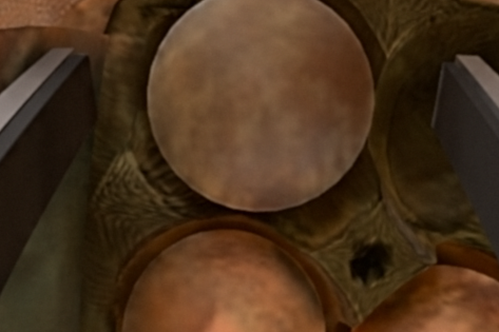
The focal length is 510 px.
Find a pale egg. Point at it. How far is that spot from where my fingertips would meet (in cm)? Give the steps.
Where the fingertips would meet: pixel (263, 88), depth ≈ 8.2 cm
Pale egg: pixel (304, 115), depth ≈ 7.1 cm
Ahead = object depth - fingertip depth = 7.1 - 8.2 = -1.1 cm
Right of the fingertips ≈ 0.6 cm
Down from the fingertips ≈ 0.4 cm
Distance = sqrt(ahead^2 + right^2 + down^2) = sqrt((-1.1)^2 + 0.6^2 + 0.4^2) = 1.3 cm
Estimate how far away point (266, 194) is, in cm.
7.8
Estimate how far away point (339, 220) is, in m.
0.087
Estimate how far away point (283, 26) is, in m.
0.073
